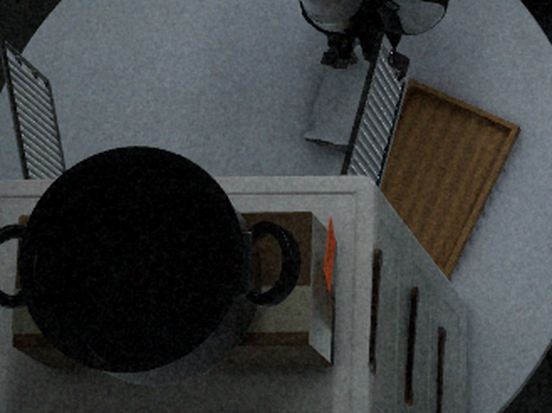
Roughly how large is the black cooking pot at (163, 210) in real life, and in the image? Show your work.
True span ~ 26.4 cm
Edges: (43, 193), (241, 340)
Span in the image = sqrt((241 - 43)**2 + (340 - 193)**2) = 247 px
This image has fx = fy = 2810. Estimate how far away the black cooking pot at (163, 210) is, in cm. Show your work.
Distance from the camera = focal length * true span / span in the image = 2810 * 26.4 / 247 = 300.3 cm
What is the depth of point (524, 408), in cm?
472.9
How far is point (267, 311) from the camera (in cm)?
306.5
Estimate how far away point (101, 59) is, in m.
4.195
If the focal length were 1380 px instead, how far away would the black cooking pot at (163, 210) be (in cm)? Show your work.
Distance from the camera = focal length * true span / span in the image = 1380 * 26.4 / 247 = 147.5 cm
